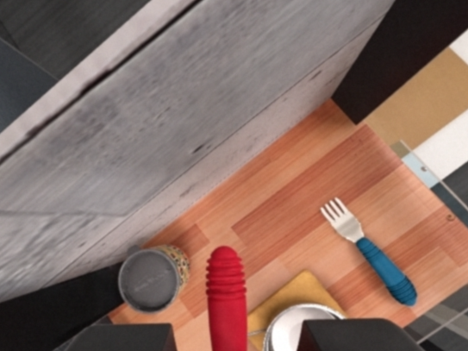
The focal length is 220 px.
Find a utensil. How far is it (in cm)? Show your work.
Pixel: (228, 340)
Edges: (207, 307), (246, 307)
Span in the image = 246 - 207 = 39 px
Real span ≈ 2.2 cm
Depth = focal length × real span / span in the image = 220 × 2.2 / 39 = 12.4 cm
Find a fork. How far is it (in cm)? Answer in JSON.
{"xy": [409, 295], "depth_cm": 24.3}
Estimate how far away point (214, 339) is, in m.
0.126
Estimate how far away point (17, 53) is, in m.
0.745
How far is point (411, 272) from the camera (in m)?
0.259
